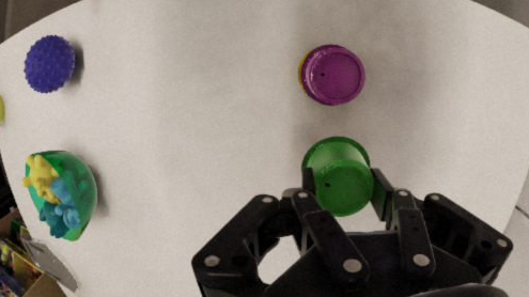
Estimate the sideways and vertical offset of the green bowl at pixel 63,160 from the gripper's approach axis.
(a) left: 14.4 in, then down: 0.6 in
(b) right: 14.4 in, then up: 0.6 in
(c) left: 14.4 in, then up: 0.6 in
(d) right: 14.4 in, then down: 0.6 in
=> (a) left: 14.4 in, then down: 0.6 in
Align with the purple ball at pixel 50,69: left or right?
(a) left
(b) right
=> (a) left
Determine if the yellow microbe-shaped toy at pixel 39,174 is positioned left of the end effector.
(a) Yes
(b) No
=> (a) Yes
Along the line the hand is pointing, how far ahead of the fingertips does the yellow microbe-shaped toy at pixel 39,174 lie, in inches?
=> 0.9 in.
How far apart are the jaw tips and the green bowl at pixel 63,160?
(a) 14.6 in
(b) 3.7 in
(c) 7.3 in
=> (a) 14.6 in
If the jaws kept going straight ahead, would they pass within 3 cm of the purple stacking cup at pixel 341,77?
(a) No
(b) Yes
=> (a) No
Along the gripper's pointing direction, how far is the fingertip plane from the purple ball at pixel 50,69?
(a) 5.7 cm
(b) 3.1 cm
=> (a) 5.7 cm
